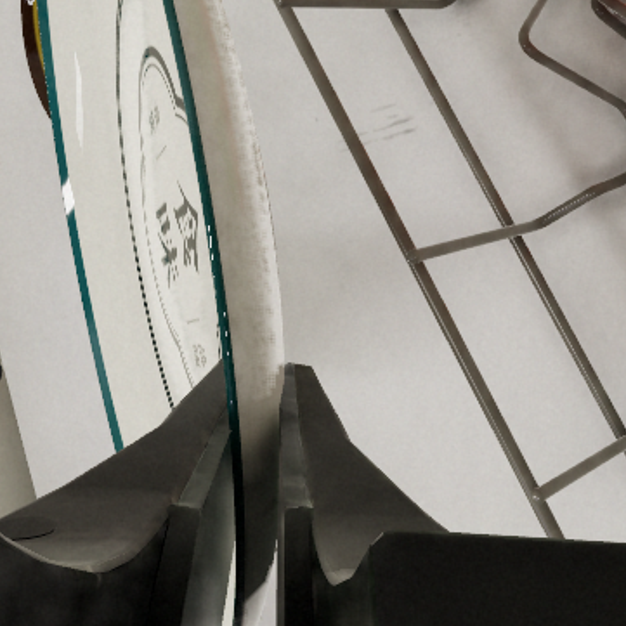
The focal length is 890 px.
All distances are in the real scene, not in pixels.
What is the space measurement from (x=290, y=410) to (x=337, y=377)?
0.34 meters

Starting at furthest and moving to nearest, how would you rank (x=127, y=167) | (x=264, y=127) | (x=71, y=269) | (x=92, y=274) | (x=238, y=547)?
(x=71, y=269) > (x=264, y=127) > (x=92, y=274) > (x=127, y=167) > (x=238, y=547)

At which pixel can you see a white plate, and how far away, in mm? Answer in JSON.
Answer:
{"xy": [174, 68], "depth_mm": 167}

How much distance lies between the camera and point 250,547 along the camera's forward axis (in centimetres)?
11.9

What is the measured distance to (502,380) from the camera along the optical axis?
387mm

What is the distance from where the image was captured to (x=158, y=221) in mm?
207

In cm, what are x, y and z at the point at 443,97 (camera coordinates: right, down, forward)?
(4.9, -8.1, 33.6)

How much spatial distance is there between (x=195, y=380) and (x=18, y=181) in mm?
514

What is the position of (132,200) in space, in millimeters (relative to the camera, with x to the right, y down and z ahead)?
(-49, -30, 239)

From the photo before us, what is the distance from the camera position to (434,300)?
0.28 metres

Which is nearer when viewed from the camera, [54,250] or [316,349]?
[316,349]

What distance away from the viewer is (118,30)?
0.21 m

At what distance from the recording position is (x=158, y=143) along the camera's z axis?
191 millimetres

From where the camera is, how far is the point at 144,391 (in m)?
0.25

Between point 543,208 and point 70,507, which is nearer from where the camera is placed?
point 70,507

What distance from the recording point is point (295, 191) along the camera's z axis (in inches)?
17.88

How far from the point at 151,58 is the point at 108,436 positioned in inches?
19.48

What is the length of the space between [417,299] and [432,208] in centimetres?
4.4
